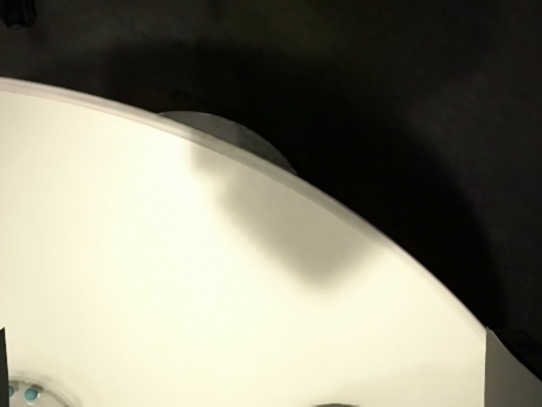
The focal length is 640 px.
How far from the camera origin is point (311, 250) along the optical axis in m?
0.371

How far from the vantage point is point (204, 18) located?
136.4cm

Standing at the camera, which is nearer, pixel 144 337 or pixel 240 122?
pixel 144 337

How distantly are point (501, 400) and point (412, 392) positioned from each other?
1.016 feet

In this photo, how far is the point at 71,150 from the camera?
35.9 cm

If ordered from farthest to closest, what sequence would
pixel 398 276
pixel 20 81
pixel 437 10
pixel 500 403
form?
1. pixel 437 10
2. pixel 398 276
3. pixel 20 81
4. pixel 500 403

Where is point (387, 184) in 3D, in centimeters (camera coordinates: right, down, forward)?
(26.8, -4.3, 145.3)

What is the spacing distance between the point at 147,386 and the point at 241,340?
0.067 metres

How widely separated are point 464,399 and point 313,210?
0.156 metres

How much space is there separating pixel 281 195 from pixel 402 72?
109.7 centimetres

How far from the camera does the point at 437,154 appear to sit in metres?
1.432

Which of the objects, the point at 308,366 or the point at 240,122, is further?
the point at 240,122

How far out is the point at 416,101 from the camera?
55.14 inches

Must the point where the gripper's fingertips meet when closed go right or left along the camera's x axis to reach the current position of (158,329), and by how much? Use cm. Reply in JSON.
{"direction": "left", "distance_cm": 6.4}

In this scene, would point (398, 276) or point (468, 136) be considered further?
point (468, 136)

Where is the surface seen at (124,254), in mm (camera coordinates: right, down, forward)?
(-86, 30, 375)

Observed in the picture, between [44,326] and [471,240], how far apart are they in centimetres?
125.5

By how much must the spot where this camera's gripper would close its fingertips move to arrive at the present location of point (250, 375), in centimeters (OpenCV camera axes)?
(-0.8, 7.6, 26.7)

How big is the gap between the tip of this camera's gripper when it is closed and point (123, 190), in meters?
0.253

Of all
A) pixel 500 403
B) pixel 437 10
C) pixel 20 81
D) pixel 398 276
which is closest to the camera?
pixel 500 403

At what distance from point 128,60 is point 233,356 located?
1116mm

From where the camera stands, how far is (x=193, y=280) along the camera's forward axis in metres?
0.378

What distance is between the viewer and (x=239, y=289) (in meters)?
0.379

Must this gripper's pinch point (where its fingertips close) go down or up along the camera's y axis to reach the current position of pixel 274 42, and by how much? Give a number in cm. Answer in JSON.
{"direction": "up", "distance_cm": 37.9}

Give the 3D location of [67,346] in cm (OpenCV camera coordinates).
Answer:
(-12.4, 8.7, 39.1)

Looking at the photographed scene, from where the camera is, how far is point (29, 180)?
0.364 m

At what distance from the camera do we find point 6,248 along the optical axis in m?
0.375
